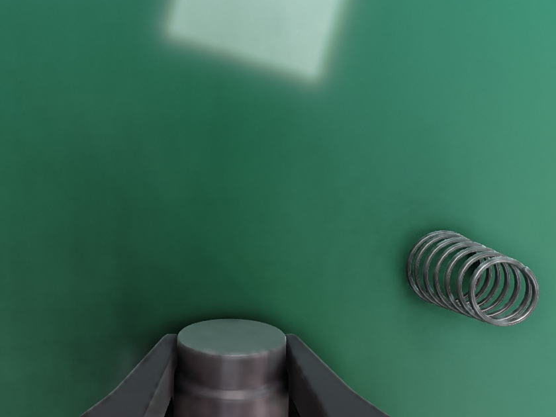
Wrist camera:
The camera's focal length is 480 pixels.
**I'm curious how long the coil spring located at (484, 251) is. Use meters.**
0.031 meters

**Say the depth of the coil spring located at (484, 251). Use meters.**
0.104 meters

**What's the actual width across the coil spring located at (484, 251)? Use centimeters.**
1.5 centimeters

